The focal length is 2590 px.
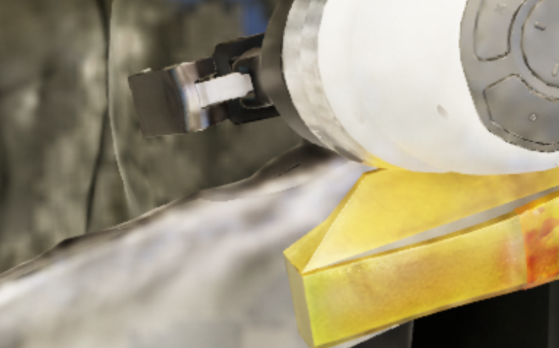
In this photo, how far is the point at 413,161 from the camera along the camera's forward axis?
3.002ft

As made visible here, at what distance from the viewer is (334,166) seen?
3.883ft

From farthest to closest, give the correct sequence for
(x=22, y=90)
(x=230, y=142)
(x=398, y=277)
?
(x=22, y=90), (x=230, y=142), (x=398, y=277)

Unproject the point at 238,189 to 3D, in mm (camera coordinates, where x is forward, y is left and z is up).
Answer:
(1157, 18, -7)

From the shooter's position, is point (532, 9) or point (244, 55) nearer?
point (532, 9)

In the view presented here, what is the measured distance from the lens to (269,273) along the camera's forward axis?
118.5 cm

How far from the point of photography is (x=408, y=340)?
129.2 cm

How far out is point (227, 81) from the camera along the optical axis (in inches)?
40.47

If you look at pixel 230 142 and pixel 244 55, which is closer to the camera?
pixel 244 55

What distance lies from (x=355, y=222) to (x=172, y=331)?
0.213 meters

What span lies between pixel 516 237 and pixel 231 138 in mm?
415

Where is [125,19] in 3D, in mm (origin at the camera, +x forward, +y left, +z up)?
(1431, 85, 85)

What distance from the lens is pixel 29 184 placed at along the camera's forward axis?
1498 millimetres

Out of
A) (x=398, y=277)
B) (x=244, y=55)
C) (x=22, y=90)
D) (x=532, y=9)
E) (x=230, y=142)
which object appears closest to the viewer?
(x=532, y=9)

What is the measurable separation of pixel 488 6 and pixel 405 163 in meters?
0.130

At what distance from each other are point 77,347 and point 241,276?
0.298 ft

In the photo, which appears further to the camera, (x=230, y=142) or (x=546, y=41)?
(x=230, y=142)

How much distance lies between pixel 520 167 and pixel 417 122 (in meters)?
0.037

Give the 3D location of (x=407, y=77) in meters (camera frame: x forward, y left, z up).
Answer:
(0.832, -0.041, 0.031)

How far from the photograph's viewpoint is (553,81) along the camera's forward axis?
0.806 metres

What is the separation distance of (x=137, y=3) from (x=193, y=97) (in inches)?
15.79

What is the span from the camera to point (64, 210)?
4.999 ft

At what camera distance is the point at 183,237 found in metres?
1.138
